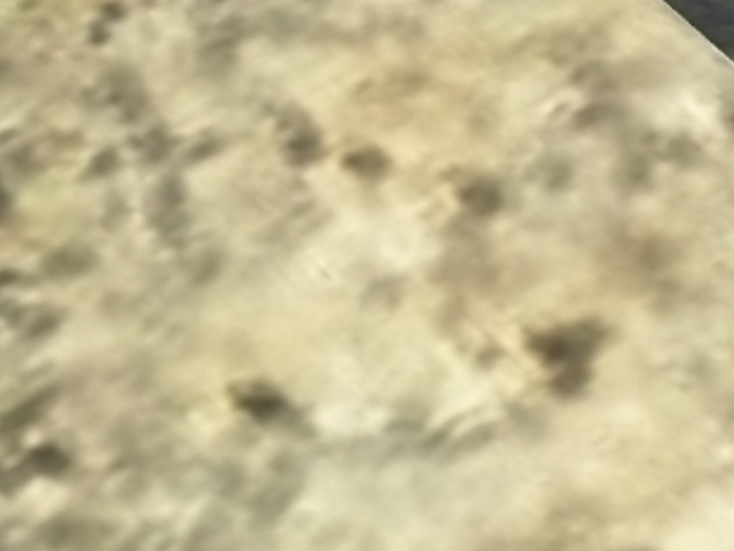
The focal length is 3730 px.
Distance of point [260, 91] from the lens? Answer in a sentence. The camera is 435 mm from point [260, 91].
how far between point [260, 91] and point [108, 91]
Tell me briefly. Roughly 18 mm in a straight line.
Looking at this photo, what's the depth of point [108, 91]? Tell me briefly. Roughly 435 mm from the viewpoint.
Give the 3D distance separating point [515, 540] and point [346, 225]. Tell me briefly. 49 mm
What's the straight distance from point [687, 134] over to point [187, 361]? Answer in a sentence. It comes to 66 mm.
